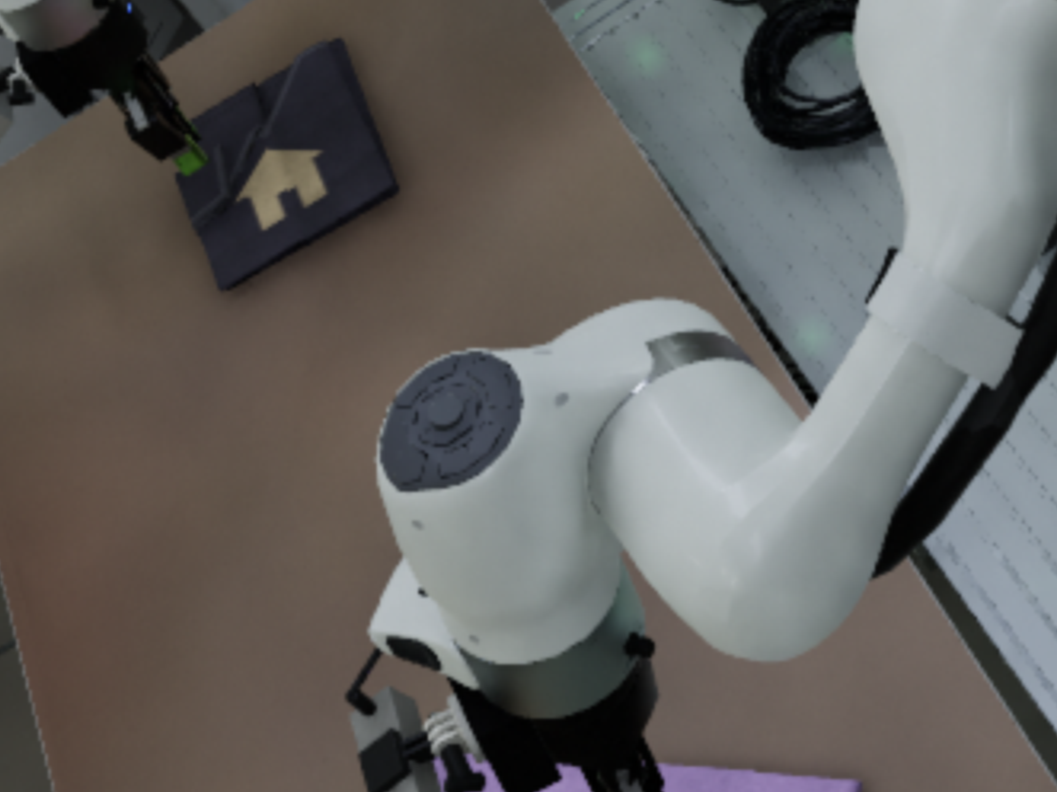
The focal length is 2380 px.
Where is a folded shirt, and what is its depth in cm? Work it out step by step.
Position in the image: (250, 215)
Edges: (188, 215), (370, 111)
Span in pixels = √((370 − 188)² + (215 − 111)²) = 210 px
Actual span ≈ 17.6 cm
Depth = focal length × actual span ÷ span in pixels = 2380 × 17.6 ÷ 210 = 199.5 cm
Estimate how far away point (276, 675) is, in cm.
168.8
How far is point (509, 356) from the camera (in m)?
1.035
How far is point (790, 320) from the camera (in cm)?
187.4
